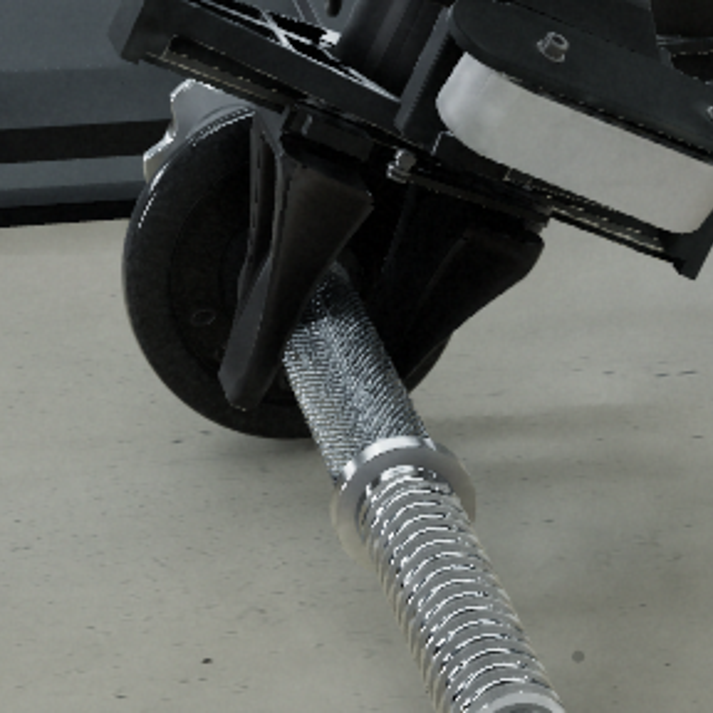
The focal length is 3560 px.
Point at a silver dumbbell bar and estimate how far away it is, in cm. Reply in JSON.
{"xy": [471, 664], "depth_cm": 73.9}
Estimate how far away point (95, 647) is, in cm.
82.5
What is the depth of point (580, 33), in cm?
83.0
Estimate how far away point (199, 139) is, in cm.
93.5
